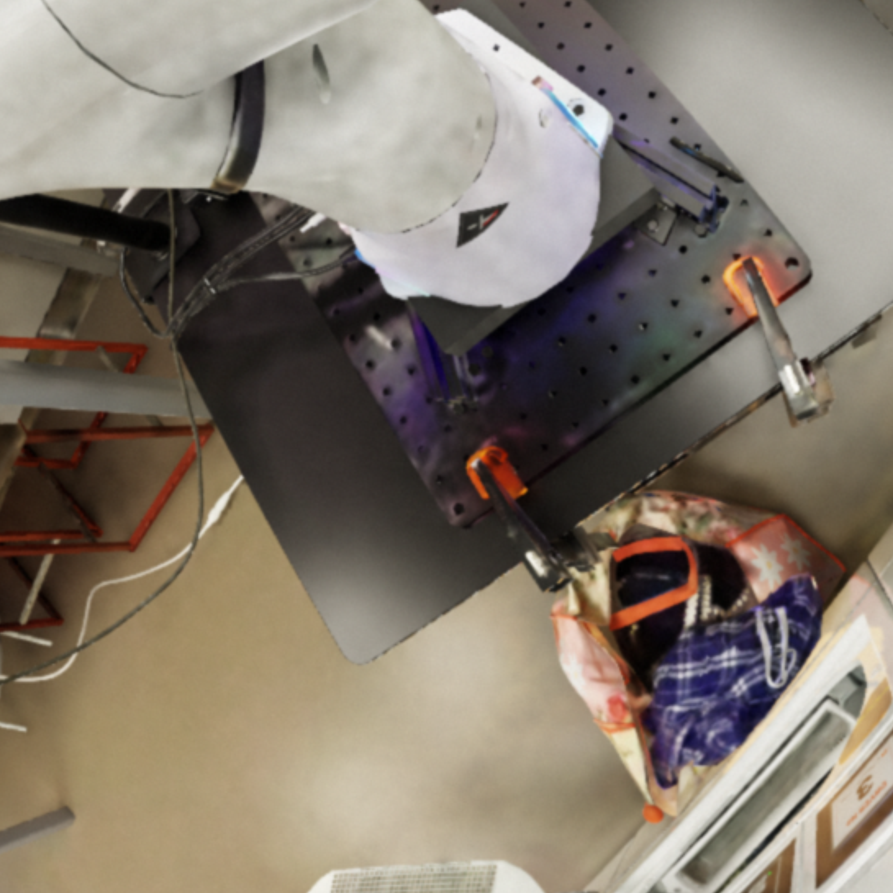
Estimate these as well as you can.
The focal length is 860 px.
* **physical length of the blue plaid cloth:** 40 centimetres
